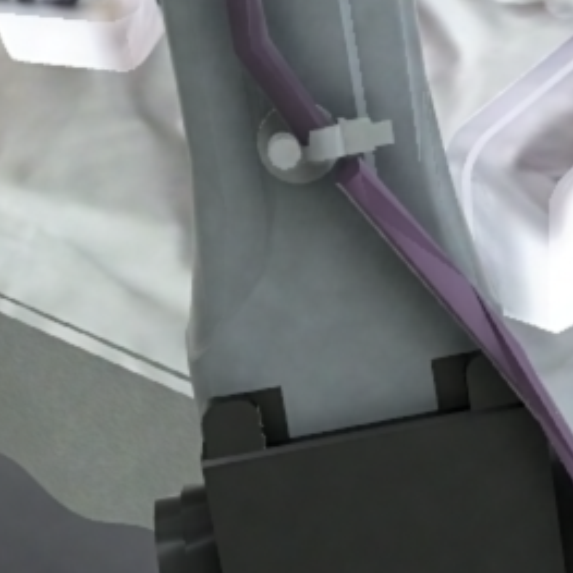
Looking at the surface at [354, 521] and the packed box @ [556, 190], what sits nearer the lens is the surface at [354, 521].
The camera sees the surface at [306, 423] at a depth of 28 cm.
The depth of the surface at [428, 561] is 29 cm.
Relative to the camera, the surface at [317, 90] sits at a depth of 26 cm.
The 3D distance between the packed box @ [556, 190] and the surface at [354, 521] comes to 22 cm.
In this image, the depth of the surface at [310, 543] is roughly 28 cm.
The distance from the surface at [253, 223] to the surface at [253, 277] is 1 cm.
